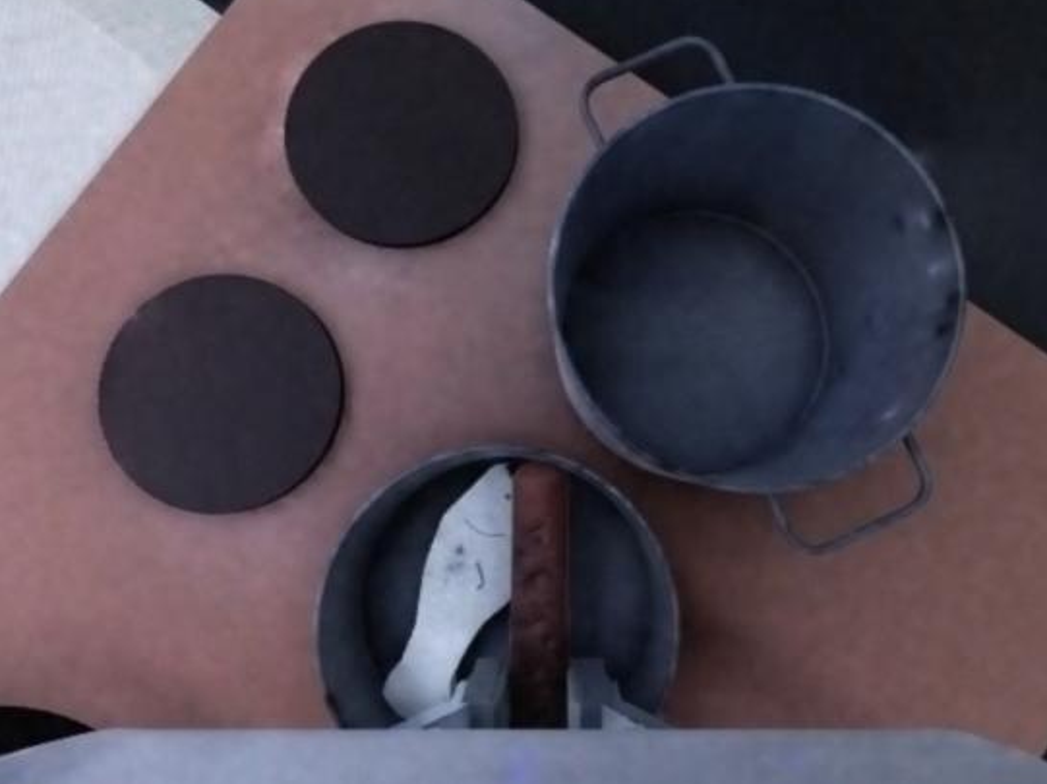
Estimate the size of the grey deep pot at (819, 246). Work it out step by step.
True size: about 12.2 cm
Edge pixels: (549, 255), (961, 337)
Size in pixels = sqrt((961 - 549)^2 + (337 - 255)^2) = 420 px
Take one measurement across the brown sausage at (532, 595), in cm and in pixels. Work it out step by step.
True size: about 1.8 cm
Edge pixels: (511, 595), (568, 595)
Size in pixels = 568 - 511 = 57 px
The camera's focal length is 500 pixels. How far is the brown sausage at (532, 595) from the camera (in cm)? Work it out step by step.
Depth = focal length * true size / size in pixels = 500 * 1.8 / 57 = 15.8 cm
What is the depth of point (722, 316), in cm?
20.6
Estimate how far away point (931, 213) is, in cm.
14.7
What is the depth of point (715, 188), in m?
0.194
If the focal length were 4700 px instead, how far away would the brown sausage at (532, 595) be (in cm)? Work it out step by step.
Depth = focal length * true size / size in pixels = 4700 * 1.8 / 57 = 148.4 cm
